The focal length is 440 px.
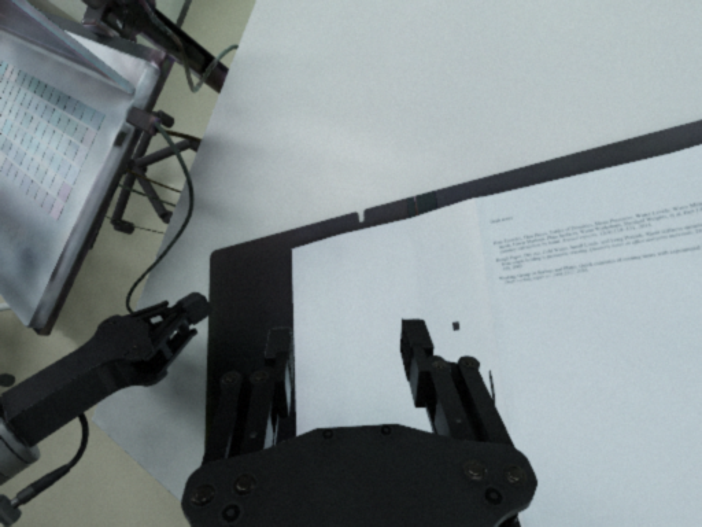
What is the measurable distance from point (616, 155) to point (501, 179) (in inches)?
3.13

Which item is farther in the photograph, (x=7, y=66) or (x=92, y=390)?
(x=7, y=66)

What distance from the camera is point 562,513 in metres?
0.28

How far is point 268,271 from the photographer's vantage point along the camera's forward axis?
0.45 meters

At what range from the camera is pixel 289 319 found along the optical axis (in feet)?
1.38

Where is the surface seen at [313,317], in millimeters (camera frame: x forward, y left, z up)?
(405, 34, -50)

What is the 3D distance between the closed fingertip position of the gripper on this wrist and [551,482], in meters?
0.20

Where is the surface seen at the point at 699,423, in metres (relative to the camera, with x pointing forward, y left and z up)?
(0.257, -0.202, -0.093)

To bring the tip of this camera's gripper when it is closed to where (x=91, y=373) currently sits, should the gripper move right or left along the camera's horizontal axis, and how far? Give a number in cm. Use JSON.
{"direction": "left", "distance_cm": 17.1}

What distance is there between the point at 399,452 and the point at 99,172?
1.269ft

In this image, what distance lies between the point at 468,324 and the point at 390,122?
8.09 inches

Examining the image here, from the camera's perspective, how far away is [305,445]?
12.3 centimetres

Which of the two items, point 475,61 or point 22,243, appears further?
point 22,243

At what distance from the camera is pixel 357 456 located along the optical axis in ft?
0.39

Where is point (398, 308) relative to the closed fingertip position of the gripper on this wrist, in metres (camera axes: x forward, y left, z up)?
(0.185, -0.041, -0.007)

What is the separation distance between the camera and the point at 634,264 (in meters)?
0.29

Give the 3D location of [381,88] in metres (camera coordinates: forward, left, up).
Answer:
(0.432, -0.030, 0.170)

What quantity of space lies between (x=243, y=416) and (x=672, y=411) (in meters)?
0.26

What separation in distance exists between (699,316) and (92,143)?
0.49 m

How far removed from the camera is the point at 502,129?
1.194ft

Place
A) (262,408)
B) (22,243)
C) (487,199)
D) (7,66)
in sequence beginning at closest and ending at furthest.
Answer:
(262,408)
(487,199)
(22,243)
(7,66)

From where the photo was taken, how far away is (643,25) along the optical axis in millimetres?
329

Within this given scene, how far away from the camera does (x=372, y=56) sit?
0.45m

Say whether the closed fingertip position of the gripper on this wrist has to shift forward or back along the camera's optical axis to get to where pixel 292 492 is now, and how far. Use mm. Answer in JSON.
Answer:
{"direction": "back", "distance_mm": 69}

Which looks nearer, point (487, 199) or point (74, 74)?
point (487, 199)

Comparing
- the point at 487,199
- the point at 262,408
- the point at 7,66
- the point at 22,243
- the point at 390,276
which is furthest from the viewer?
the point at 7,66

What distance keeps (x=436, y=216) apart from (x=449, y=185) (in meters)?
0.03
